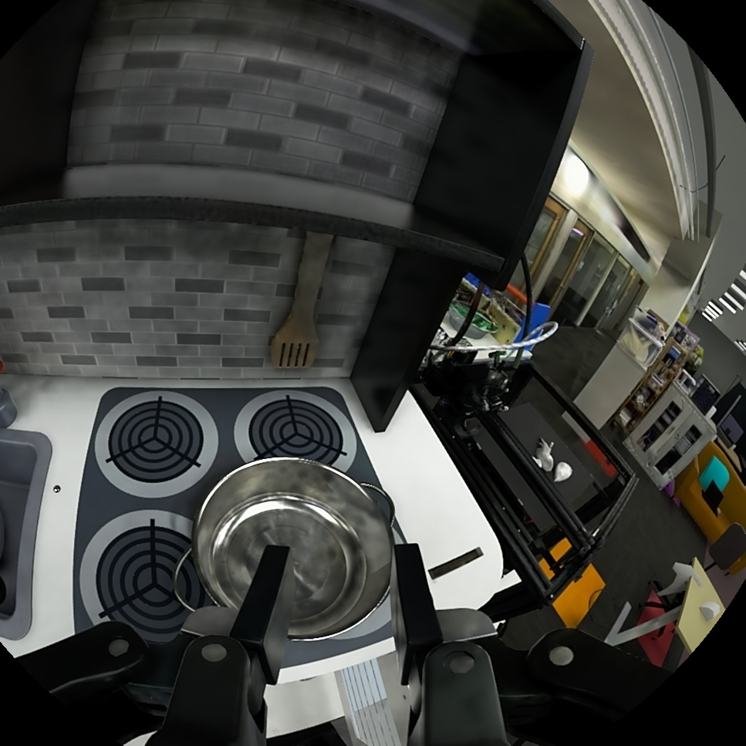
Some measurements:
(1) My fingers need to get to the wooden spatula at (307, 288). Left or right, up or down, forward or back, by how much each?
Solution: 0.035 metres left, 0.116 metres up and 0.192 metres forward, gripper frame.
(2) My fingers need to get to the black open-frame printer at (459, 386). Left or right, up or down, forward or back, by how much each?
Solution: 0.152 metres right, 0.010 metres up and 0.337 metres forward, gripper frame.
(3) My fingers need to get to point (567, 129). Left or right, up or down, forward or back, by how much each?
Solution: 0.129 metres right, 0.194 metres up and 0.045 metres forward, gripper frame.
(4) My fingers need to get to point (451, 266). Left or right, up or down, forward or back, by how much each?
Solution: 0.076 metres right, 0.124 metres up and 0.140 metres forward, gripper frame.
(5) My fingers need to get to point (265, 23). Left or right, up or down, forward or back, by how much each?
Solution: 0.056 metres left, 0.292 metres up and 0.054 metres forward, gripper frame.
